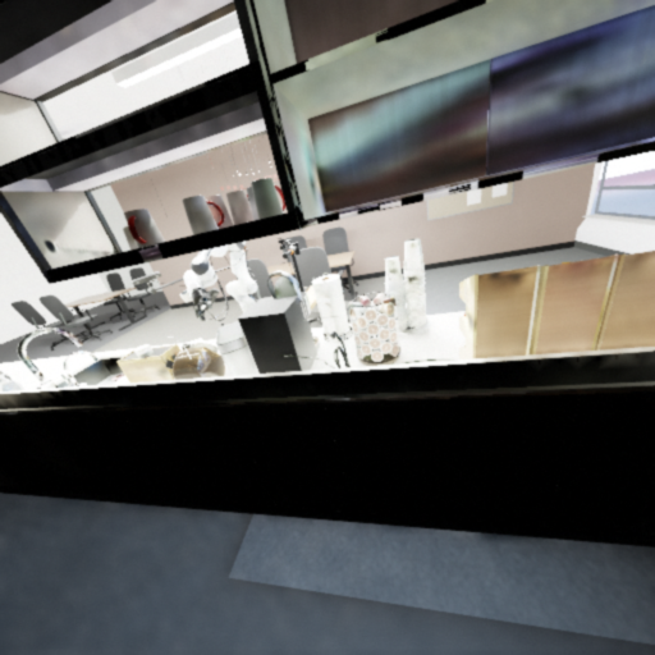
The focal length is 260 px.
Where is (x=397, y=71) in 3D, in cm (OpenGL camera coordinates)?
(18.3, 67.4, -68.2)

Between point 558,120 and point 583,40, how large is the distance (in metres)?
0.173

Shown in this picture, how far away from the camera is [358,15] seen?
754 mm

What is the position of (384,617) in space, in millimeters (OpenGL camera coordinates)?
(229, -1166, -1043)

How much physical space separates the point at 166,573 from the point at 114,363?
139.3 centimetres

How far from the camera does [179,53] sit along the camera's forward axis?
1.822 m

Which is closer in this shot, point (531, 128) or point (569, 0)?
point (569, 0)

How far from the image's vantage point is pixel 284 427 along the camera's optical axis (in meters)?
1.132

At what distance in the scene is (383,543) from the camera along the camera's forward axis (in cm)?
126.3

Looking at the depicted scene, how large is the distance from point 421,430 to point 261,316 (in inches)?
29.68

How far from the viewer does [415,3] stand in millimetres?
723

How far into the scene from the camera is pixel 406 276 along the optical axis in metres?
1.161

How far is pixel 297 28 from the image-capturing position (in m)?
0.789

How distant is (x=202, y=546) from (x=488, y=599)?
138.3cm

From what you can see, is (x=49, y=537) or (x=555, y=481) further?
(x=49, y=537)

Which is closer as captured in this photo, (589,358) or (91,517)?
(589,358)

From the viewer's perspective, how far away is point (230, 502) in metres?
1.507
